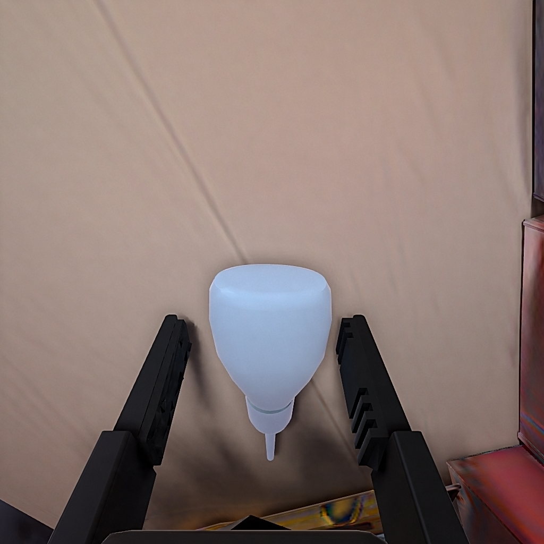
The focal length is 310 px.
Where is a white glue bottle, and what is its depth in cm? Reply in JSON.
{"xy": [282, 323], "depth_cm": 8.2}
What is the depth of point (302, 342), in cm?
8.6
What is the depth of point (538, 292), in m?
0.096
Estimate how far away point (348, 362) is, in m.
0.088
